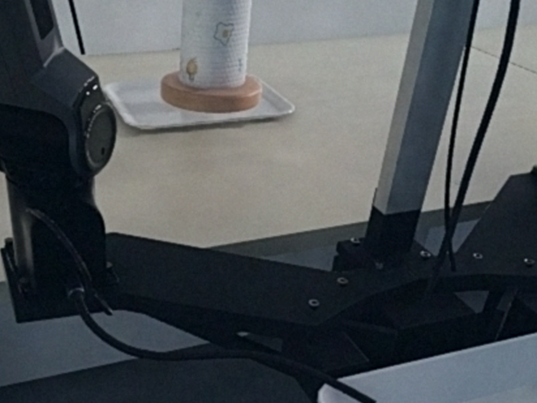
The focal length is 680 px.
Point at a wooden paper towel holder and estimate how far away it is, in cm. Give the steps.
Location: (240, 102)
Edges: (160, 90), (260, 95)
Size in pixels = √((260 − 160)² + (95 − 90)²) = 100 px
Real size ≈ 12.5 cm
Distance = focal length × real size / size in pixels = 680 × 12.5 / 100 = 85.0 cm
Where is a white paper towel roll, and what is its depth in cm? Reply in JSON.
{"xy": [214, 29], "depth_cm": 80.3}
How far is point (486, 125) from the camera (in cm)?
53.6
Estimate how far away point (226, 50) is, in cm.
81.8
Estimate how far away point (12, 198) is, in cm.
54.5
